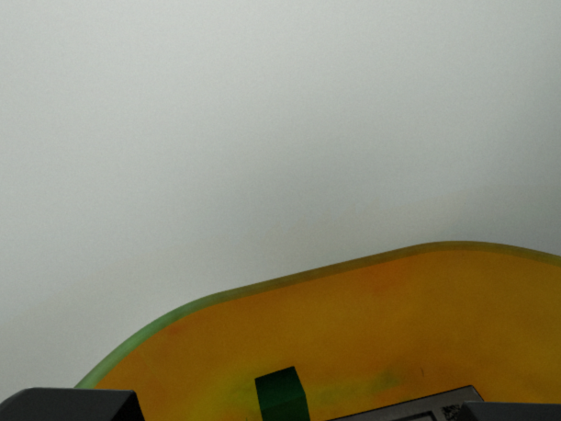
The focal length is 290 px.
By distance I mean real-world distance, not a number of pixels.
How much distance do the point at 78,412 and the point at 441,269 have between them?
0.665 ft

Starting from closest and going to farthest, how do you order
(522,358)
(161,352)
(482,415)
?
1. (482,415)
2. (161,352)
3. (522,358)

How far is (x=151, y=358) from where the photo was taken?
0.525 feet

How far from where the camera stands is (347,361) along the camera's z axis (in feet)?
0.71

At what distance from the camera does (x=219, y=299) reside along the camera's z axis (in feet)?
0.57

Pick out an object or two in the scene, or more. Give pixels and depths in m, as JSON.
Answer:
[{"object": "green cube", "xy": [276, 395], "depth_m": 0.181}]

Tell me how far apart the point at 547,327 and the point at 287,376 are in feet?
0.55

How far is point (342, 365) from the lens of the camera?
0.709ft

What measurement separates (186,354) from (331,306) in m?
0.10

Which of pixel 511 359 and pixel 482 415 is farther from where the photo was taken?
pixel 511 359

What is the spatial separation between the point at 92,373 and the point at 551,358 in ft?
0.86

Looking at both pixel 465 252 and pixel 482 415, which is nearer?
pixel 482 415

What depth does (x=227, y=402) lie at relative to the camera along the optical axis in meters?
0.20

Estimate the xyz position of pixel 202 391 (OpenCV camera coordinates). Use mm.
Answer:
(-51, 122, 188)

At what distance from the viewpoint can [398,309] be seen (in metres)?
0.20

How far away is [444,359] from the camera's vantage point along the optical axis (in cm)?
22.2

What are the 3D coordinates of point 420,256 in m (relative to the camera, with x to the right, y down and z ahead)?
(0.092, 0.032, 0.185)

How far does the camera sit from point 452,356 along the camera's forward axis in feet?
0.71
